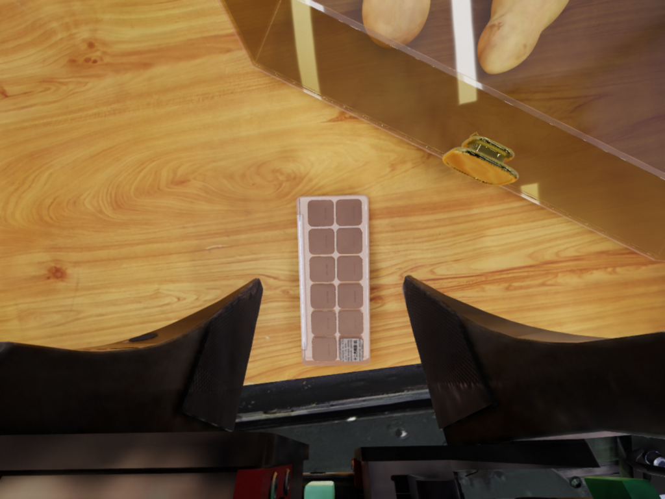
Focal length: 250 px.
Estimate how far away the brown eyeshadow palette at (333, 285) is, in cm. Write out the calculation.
Real size ≈ 12.8 cm
Opposite edges: (332, 195), (335, 365)
Size in pixels = √((335 − 332)² + (365 − 195)²) = 170 px
Distance = focal length × real size ÷ size in pixels = 250 × 12.8 ÷ 170 = 18.8 cm
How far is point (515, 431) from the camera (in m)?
0.063
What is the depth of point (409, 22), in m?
0.141
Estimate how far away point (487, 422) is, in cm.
7.5
